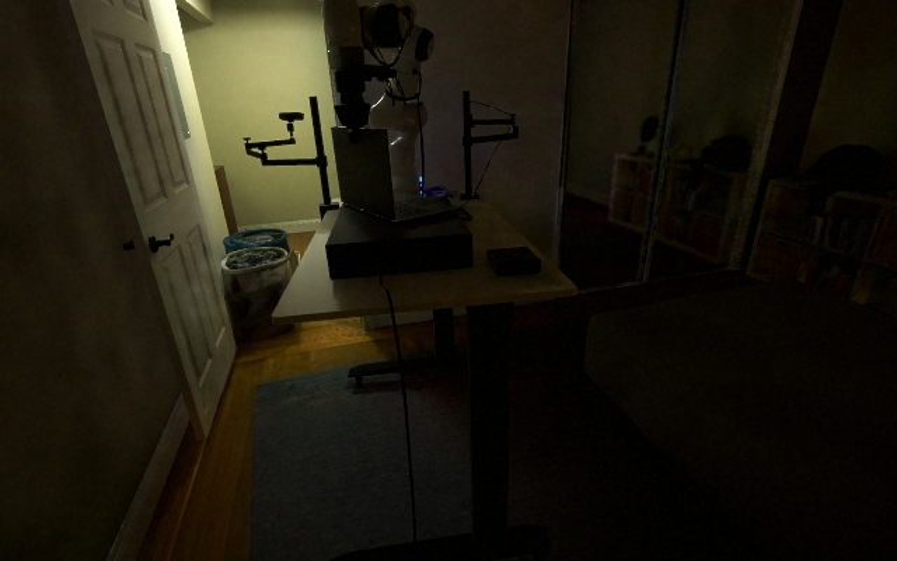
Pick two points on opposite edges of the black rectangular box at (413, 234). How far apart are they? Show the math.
True size ≈ 35.0 cm
Opposite edges: (326, 242), (469, 230)
Apparent size = √((469 − 326)² + (242 − 230)²) = 144 px
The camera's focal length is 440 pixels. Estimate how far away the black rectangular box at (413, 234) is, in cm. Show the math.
Distance = focal length × true size ÷ apparent size = 440 × 35.0 ÷ 144 = 106.9 cm
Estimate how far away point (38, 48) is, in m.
1.329
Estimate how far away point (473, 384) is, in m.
1.092
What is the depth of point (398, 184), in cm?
179.0
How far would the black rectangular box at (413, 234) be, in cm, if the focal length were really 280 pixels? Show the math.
Distance = focal length × true size ÷ apparent size = 280 × 35.0 ÷ 144 = 68.1 cm
